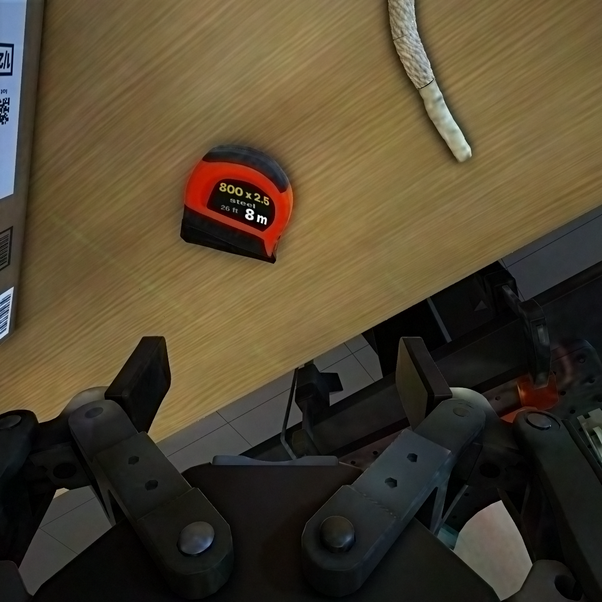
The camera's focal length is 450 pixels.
In the end effector frame, what up/down move lines me up with the white rope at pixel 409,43, in mm? Positive means down. -116
How far forward of the tool tip is the white rope, along the tool axis, in mm? 193
Gripper-to-pixel 374,111 alignment offset, please. Use mm. Count right and down as positive. (62, -73)
What's the camera depth reading for pixel 231,242, in mm? 348
sideways and vertical correction to aim the gripper at pixel 476,76, in mm? Count right and down as positive. (133, -96)
What depth would a depth sensor at the camera report for pixel 476,76, in mm? 325
How far past the fingertips, in the pointing direction, is pixel 374,111, in mm? 212
